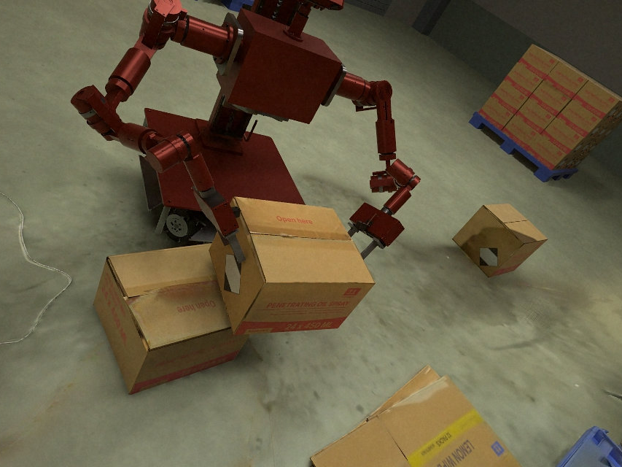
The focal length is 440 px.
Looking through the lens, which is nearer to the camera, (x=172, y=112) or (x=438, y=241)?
(x=172, y=112)

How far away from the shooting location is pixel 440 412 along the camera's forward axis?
5.180 feet

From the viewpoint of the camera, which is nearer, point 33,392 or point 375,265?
point 33,392

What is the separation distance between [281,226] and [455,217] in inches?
82.02

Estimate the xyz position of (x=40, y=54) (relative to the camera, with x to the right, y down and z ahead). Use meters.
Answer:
(-1.305, -0.864, 2.089)

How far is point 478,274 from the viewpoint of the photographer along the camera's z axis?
2.547 meters

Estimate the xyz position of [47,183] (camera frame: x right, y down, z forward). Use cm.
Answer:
(-92.7, -17.6, 152.6)

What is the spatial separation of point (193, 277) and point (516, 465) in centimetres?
128.7

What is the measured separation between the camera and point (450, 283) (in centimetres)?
232.8

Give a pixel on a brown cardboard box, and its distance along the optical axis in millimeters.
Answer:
(272,287), 1038 millimeters

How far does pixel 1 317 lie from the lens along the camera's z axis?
3.691ft

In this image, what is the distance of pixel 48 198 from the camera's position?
58.21 inches

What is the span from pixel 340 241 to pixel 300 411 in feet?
1.768

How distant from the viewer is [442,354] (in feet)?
6.149

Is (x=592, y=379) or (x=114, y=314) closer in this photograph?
(x=114, y=314)

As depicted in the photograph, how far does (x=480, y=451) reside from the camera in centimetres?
153.4

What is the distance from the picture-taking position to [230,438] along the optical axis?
3.896 ft

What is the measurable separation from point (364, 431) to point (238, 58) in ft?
3.872
